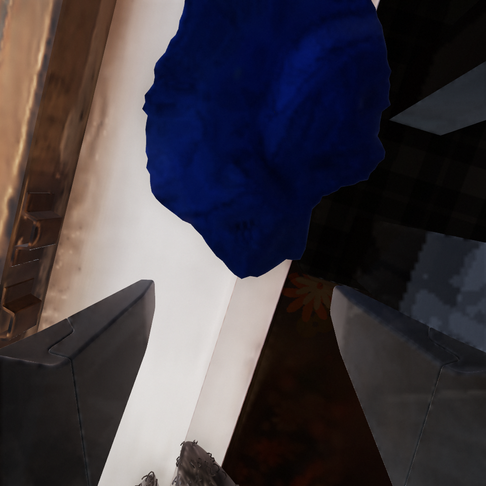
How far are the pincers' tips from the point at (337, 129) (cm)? 7.0 cm
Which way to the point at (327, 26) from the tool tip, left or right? Right
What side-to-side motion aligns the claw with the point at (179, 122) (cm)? Left by 2.4 cm
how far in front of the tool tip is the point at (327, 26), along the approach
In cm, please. 4.6 cm
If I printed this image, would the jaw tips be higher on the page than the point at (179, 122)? No
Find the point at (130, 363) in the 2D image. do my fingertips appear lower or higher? Higher
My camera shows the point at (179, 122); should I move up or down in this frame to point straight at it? Up
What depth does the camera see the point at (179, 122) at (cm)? 14.3 cm
